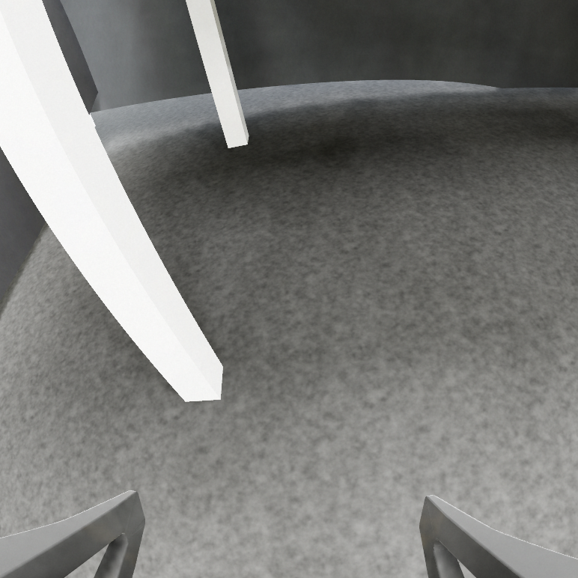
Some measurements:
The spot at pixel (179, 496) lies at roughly 13.1 inches from the camera.
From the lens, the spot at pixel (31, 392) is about 17.4 inches away.
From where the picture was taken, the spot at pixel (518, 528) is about 10.1 inches away.
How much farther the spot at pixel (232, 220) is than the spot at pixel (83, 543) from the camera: 20.5 inches.
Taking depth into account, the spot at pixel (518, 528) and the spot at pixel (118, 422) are 16.3 inches apart.
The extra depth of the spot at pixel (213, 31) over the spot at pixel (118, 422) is 7.1 inches.
